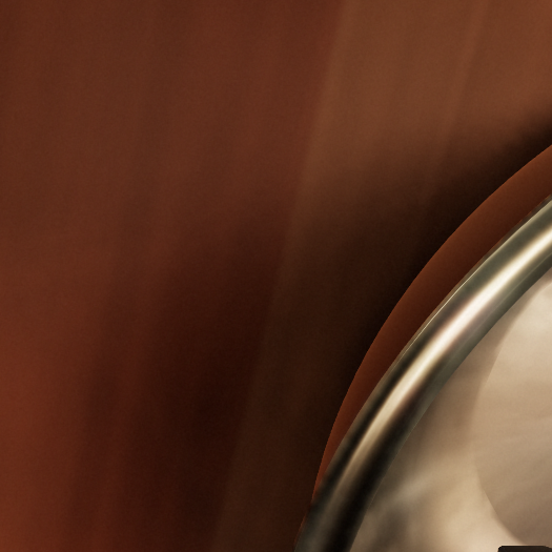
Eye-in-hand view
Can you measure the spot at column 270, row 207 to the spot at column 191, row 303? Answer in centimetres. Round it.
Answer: 1 cm
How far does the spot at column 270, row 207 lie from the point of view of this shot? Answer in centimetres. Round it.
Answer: 12 cm
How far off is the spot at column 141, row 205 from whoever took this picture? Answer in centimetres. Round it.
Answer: 12 cm
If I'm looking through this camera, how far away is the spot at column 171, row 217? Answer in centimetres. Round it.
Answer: 12 cm
